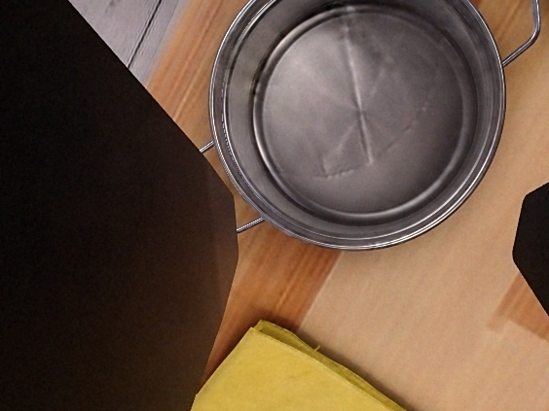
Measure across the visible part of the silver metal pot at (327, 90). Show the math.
Actual size ≈ 10.1 cm
Edges: (210, 74), (504, 116)
Apparent size = √((504 − 210)² + (116 − 74)²) = 297 px
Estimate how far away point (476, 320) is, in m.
0.17
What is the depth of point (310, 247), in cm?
18.6
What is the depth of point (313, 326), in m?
0.18
